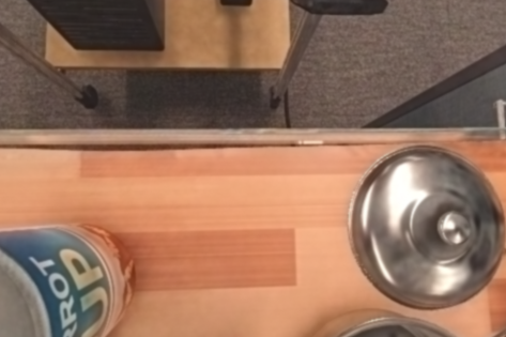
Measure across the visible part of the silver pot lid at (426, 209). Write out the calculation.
Actual size ≈ 8.9 cm
Opposite edges: (426, 145), (426, 310)
Size in the image = 310 - 145 = 165 px
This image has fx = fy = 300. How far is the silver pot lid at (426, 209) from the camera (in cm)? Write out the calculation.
Depth = focal length × actual size / size in the image = 300 × 8.9 / 165 = 16.2 cm
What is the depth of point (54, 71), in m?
0.519
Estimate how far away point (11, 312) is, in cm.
8.4
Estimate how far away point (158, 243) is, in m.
0.157
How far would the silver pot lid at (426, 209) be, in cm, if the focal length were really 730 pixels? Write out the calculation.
Depth = focal length × actual size / size in the image = 730 × 8.9 / 165 = 39.4 cm
